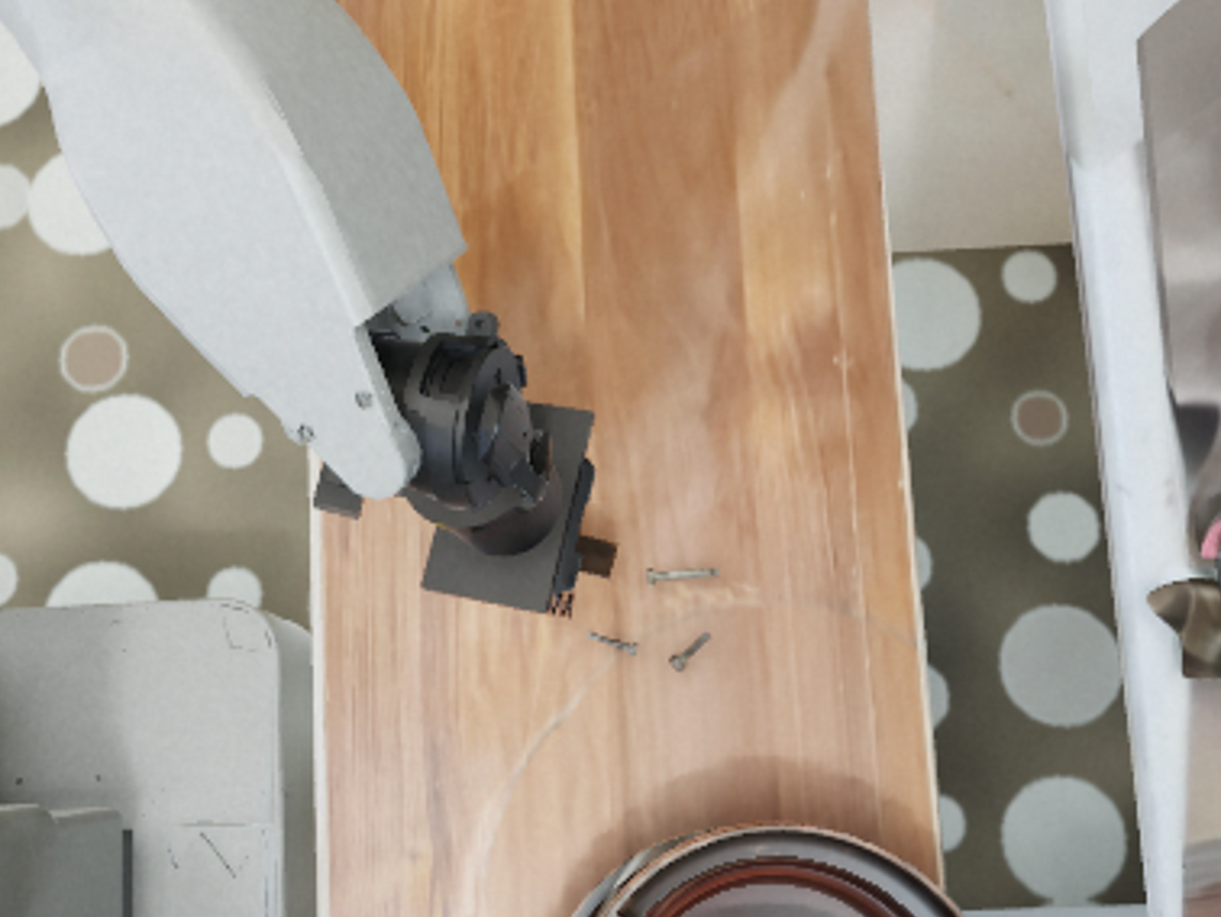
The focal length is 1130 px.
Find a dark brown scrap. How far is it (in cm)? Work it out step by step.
Location: (1206, 650)
Edges: (1178, 581), (1211, 680)
Size in the image = √((1211 − 1178)² + (680 − 581)²) = 104 px
Real size ≈ 4.1 cm
Distance = focal length × real size ÷ size in the image = 1130 × 4.1 ÷ 104 = 44.5 cm
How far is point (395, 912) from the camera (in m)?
0.676
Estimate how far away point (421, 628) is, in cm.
69.8
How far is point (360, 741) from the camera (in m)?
0.690
